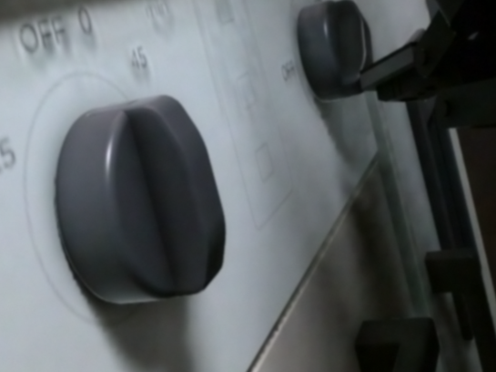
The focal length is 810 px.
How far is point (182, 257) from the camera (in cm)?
15.5
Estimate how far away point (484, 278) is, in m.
0.633
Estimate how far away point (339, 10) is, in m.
0.321
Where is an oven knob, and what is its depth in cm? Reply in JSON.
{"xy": [326, 62], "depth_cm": 30.3}
